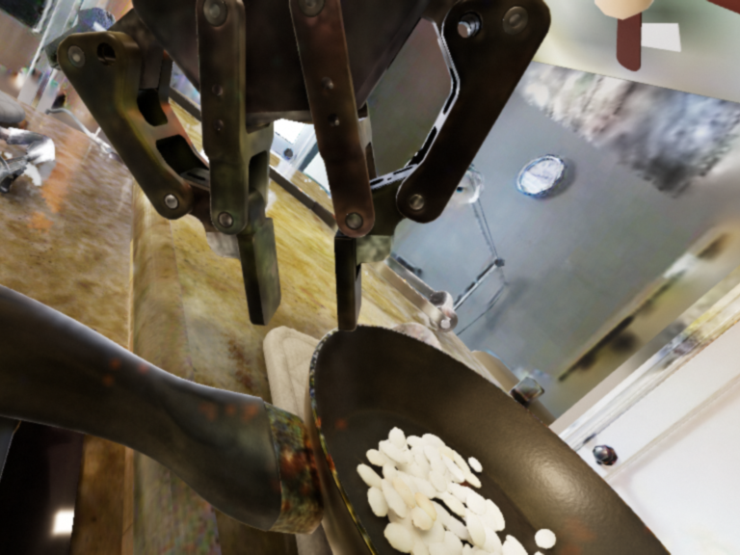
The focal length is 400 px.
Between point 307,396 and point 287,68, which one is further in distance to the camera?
point 307,396

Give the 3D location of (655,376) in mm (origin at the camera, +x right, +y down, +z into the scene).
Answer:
(911, 322, 1415)

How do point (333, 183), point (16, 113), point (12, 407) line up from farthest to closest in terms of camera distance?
point (16, 113) → point (333, 183) → point (12, 407)

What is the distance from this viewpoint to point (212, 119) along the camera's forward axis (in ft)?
0.352

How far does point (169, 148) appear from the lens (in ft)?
0.452

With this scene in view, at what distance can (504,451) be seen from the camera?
0.260 metres

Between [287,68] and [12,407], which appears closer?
[12,407]

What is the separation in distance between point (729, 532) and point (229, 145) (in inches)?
65.16

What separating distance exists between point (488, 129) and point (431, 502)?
162mm

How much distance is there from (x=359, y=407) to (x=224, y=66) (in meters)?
0.180

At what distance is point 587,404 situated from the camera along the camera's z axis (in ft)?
4.986

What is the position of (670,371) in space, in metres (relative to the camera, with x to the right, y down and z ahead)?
(0.945, 0.302, 1.402)

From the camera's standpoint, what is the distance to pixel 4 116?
52.5cm

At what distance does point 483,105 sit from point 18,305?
11.7 centimetres

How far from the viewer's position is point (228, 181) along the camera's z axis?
119mm

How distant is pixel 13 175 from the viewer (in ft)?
1.366

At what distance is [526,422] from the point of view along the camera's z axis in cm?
26.7
